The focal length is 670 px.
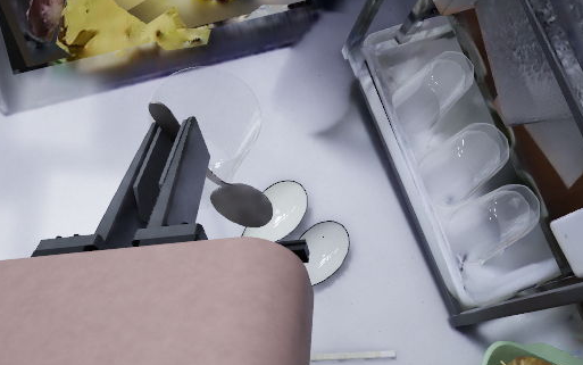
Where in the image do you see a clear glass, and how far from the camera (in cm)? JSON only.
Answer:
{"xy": [483, 220], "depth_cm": 55.8}

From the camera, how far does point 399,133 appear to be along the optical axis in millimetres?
621

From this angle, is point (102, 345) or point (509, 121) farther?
point (509, 121)

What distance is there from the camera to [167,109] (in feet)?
1.019

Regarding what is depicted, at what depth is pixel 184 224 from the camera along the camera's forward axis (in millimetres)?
253

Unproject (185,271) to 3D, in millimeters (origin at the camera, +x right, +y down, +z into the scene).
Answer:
(-35, 30, 224)

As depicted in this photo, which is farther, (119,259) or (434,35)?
(434,35)

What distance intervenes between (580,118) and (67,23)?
0.471m

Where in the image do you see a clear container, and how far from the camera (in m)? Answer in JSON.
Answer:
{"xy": [461, 177], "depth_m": 0.572}

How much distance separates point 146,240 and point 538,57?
0.277 m

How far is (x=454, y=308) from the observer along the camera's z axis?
0.591 meters

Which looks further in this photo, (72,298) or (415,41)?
(415,41)

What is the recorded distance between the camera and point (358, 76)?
0.636 meters

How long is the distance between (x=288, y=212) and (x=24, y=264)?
0.366 metres

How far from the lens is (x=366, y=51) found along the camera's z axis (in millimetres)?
640

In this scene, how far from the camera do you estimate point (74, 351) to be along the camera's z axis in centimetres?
20.6

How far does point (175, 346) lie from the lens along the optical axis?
0.651 feet

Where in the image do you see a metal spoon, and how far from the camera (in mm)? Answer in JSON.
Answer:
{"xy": [238, 197], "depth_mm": 425}

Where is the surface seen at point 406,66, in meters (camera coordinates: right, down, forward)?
(0.111, -0.113, 0.659)

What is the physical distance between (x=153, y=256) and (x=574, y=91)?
24.9 centimetres
